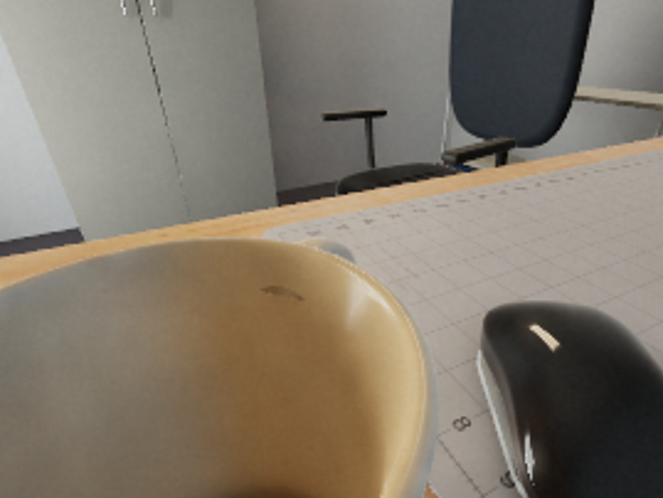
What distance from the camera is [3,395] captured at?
0.231ft

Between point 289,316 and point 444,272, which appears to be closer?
point 289,316

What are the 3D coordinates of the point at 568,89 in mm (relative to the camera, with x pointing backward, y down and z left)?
(-1073, -451, -688)

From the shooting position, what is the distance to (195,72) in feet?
5.617

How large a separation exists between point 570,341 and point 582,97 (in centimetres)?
189.3

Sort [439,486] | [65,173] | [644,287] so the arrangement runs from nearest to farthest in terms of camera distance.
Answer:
1. [439,486]
2. [644,287]
3. [65,173]

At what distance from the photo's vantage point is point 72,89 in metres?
1.570

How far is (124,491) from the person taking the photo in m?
0.096

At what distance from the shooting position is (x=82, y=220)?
1.763m

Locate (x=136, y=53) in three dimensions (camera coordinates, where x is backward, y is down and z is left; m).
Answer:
(-1.604, -0.758, 0.747)

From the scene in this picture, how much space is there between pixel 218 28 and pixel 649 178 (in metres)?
1.727

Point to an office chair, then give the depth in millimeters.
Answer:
(531, 25), 1101 millimeters

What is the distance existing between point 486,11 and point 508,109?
308mm

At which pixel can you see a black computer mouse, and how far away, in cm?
[592, 380], 12.0 cm

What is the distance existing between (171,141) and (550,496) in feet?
6.351

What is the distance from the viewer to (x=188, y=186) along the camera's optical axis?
1.887 meters

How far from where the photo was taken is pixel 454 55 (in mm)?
1386

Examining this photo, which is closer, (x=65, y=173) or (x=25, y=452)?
(x=25, y=452)

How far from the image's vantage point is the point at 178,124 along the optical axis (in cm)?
176.4
